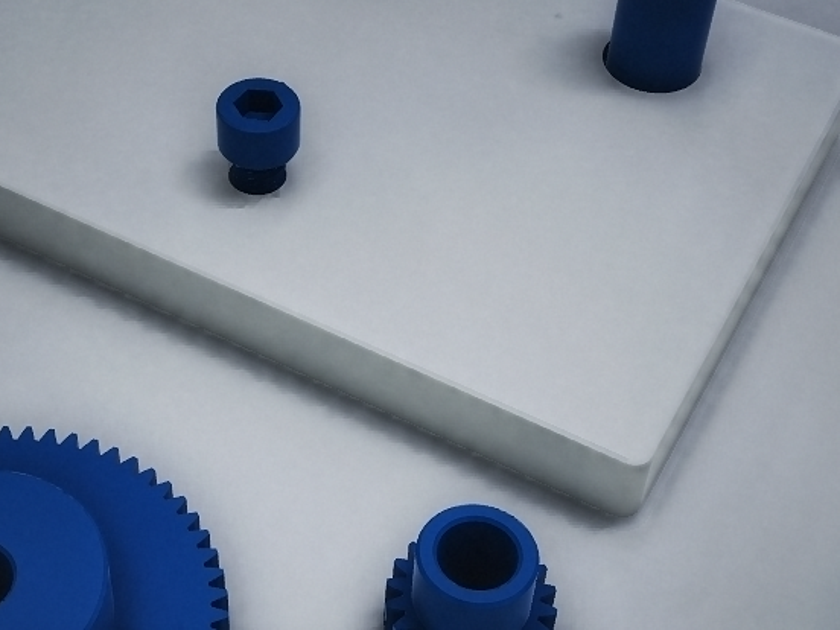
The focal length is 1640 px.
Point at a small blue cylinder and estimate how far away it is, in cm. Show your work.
Location: (264, 140)
Edge pixels: (258, 77), (258, 194)
Size in the image = 194 - 77 = 117 px
Physical size ≈ 1.8 cm
Distance = focal length × physical size / size in the image = 1640 × 1.8 / 117 = 25.2 cm
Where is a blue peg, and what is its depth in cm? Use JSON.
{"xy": [664, 47], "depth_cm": 27.1}
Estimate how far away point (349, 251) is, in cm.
25.0
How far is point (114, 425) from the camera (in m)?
0.243
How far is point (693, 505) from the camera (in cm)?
23.6
